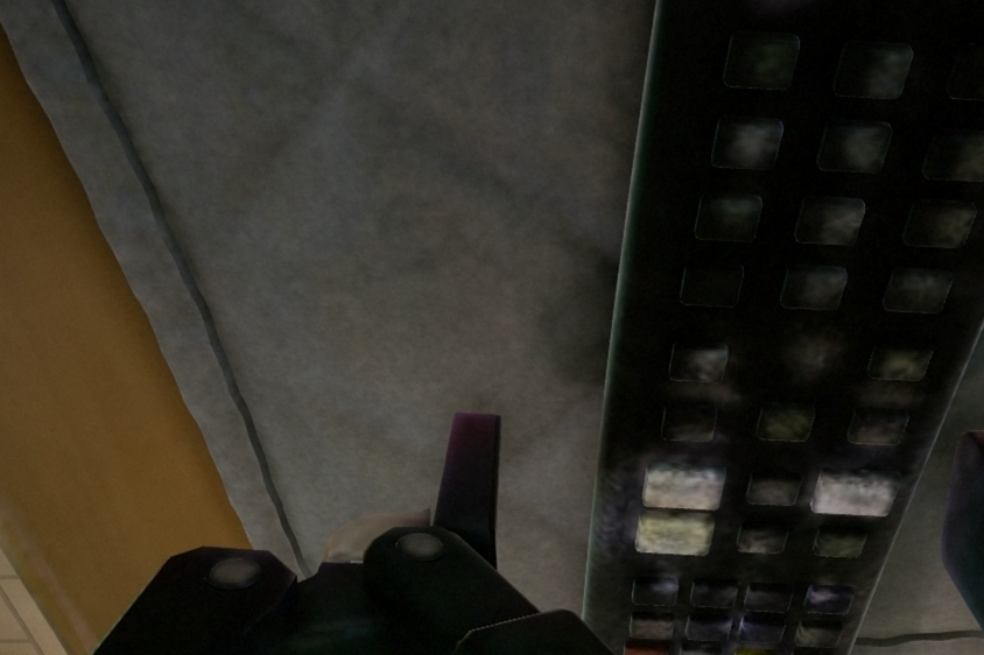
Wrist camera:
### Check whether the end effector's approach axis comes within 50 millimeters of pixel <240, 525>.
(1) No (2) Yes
(1)

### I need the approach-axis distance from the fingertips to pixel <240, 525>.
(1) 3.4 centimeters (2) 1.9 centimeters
(1)

